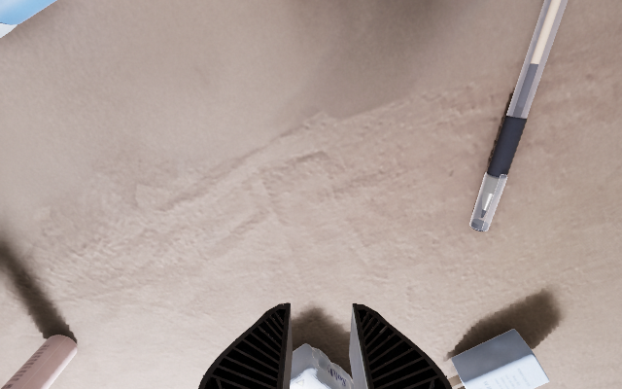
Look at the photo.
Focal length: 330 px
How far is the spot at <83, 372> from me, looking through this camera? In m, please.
0.239 m.
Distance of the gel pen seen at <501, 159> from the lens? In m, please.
0.170 m.
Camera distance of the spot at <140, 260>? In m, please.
0.203 m.
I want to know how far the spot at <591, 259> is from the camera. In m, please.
0.205 m.
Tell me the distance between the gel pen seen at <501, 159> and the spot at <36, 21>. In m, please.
0.237 m.
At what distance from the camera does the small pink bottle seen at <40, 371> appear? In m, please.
0.199 m.
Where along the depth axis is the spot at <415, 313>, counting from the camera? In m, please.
0.220 m.
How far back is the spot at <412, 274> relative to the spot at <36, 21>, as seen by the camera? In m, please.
0.055 m.
